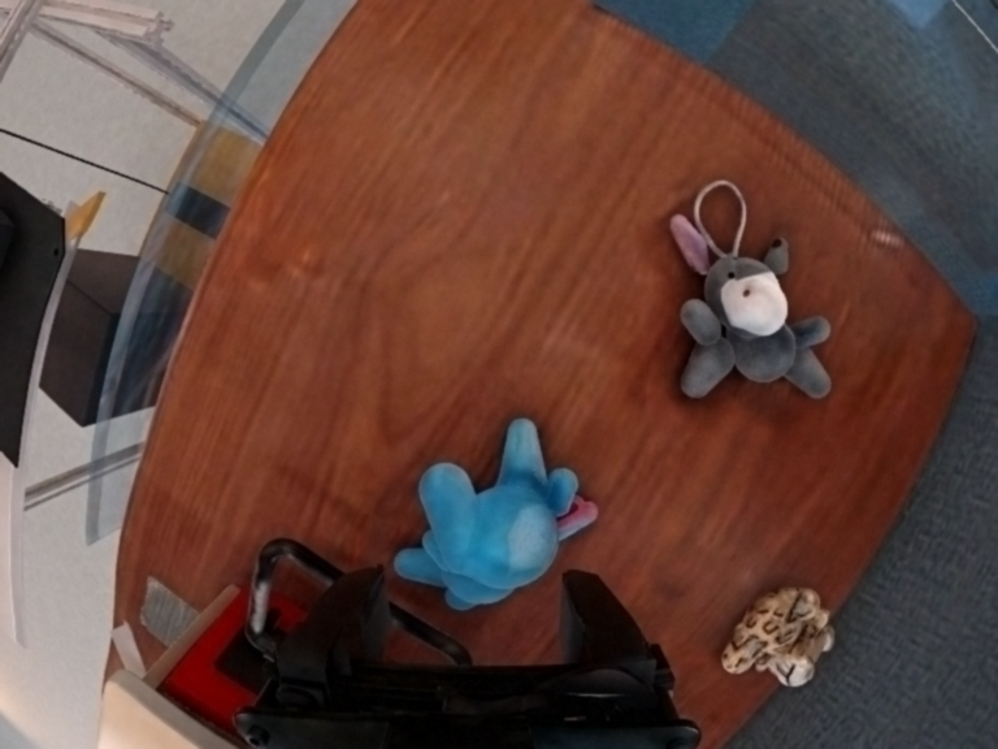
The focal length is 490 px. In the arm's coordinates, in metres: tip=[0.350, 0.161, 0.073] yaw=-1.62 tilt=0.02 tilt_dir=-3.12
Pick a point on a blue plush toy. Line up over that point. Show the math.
Blue plush toy: at (478, 570)
Where the gripper would land: (476, 568)
Gap right in the picture ≈ 0.000 m
Gap up in the picture ≈ -0.001 m
Picture right, in the arm's axes = (cos(yaw), sin(yaw)) = (cos(-1.62), sin(-1.62)) = (-0.049, -0.999)
Picture up, in the arm's axes = (-sin(yaw), cos(yaw)) = (0.999, -0.049)
Move = gap right × picture right + gap up × picture up = 0.000 × (-0.049, -0.999) + (-0.001) × (0.999, -0.049) = (-0.001, 0.000) m
Goal = tip + move = (0.350, 0.161) + (-0.001, 0.000) = (0.349, 0.161) m
Distance to move = √((-0.001)² + 0.000²) = 0.001 m
Lined up before the move (within 0.02 m)? 0.001 < 0.02, so yes
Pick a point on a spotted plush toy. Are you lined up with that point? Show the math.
Spotted plush toy: at (777, 620)
Where the gripper would land: (476, 568)
Gap right in the picture ≈ 0.143 m
Gap up in the picture ≈ -0.054 m
Picture right, in the arm's axes = (cos(yaw), sin(yaw)) = (cos(-1.62), sin(-1.62)) = (-0.049, -0.999)
Picture up, in the arm's axes = (-sin(yaw), cos(yaw)) = (0.999, -0.049)
Move = gap right × picture right + gap up × picture up = 0.143 × (-0.049, -0.999) + (-0.054) × (0.999, -0.049) = (-0.061, -0.140) m
Goal = tip + move = (0.350, 0.161) + (-0.061, -0.140) = (0.289, 0.021) m
Distance to move = √((-0.061)² + (-0.140)²) = 0.153 m
Lined up (within 0.02 m)? 0.153 ≥ 0.02, so no
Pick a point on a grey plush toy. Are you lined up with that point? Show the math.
Grey plush toy: at (780, 347)
Where the gripper would land: (476, 568)
Gap right in the picture ≈ 0.120 m
Gap up in the picture ≈ 0.077 m
Picture right, in the arm's axes = (cos(yaw), sin(yaw)) = (cos(-1.62), sin(-1.62)) = (-0.049, -0.999)
Picture up, in the arm's axes = (-sin(yaw), cos(yaw)) = (0.999, -0.049)
Move = gap right × picture right + gap up × picture up = 0.120 × (-0.049, -0.999) + 0.077 × (0.999, -0.049) = (0.071, -0.124) m
Goal = tip + move = (0.350, 0.161) + (0.071, -0.124) = (0.421, 0.037) m
Distance to move = √(0.071² + (-0.124)²) = 0.143 m
Lined up (within 0.02 m)? 0.143 ≥ 0.02, so no
